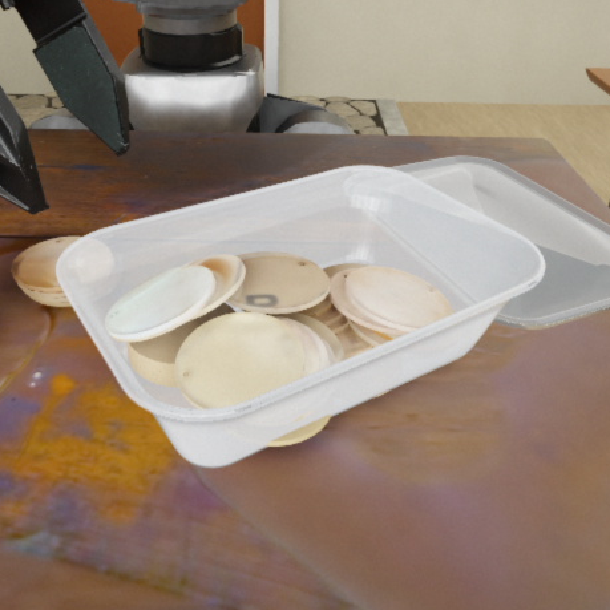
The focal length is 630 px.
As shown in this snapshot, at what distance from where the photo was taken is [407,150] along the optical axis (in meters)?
0.471

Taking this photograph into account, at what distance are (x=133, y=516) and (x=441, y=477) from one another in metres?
0.107

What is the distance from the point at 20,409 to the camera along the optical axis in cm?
24.5

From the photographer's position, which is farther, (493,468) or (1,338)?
(1,338)

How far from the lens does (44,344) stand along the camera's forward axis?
10.91 inches

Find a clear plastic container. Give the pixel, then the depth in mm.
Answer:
(348, 215), 327 mm

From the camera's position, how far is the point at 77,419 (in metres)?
0.243

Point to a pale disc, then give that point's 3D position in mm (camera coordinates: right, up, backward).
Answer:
(141,305), at (-67, 0, -256)

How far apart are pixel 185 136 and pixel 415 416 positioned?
0.320 meters

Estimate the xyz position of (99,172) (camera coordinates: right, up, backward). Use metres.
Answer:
(-0.143, 0.092, -0.425)

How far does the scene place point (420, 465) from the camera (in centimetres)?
23.4

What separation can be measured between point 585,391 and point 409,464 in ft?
0.287

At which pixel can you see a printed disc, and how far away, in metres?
(299,283), 0.269 metres

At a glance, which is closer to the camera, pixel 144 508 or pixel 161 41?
pixel 144 508

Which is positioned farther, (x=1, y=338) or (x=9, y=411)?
(x=1, y=338)

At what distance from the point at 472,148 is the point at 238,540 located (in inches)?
14.42

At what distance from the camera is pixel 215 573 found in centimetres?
19.7

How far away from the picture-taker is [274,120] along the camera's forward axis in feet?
1.953

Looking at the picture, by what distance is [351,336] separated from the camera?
0.900 ft

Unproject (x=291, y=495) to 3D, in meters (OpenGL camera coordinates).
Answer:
(-0.005, -0.065, -0.221)
